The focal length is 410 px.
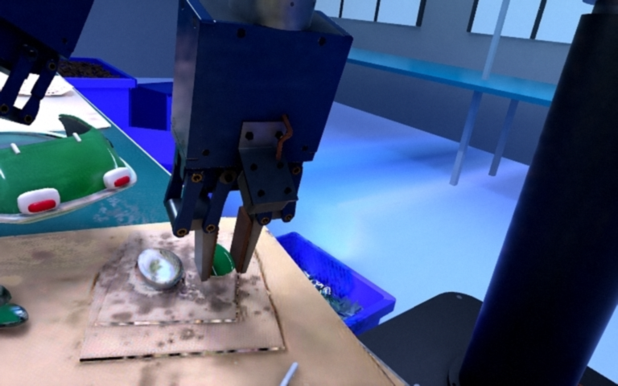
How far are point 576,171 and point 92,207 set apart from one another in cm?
56.2

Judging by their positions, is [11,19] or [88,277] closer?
[11,19]

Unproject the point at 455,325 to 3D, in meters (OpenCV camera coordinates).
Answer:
(0.306, 0.277, 0.868)

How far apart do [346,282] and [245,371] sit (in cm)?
89.8

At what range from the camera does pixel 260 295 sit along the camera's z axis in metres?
0.337

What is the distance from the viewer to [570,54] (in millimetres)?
513

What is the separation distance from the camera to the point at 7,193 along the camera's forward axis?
268mm

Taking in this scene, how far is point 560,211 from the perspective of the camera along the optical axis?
1.699ft

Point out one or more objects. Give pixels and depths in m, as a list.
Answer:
- stained cardboard square (180,338): 0.283 m
- green housing (56,186): 0.291 m
- small white dish (166,271): 0.340 m

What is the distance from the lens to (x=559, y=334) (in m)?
0.556

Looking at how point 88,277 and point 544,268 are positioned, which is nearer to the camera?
point 88,277

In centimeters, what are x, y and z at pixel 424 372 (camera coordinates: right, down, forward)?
(20.5, 31.9, 73.6)

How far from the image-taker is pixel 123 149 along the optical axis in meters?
0.640

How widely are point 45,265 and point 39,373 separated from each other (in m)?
0.121

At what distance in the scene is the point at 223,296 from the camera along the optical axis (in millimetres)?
326

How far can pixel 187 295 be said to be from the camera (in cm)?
32.2

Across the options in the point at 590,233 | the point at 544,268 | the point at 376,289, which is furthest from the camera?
the point at 376,289

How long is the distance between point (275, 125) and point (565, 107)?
0.437 metres
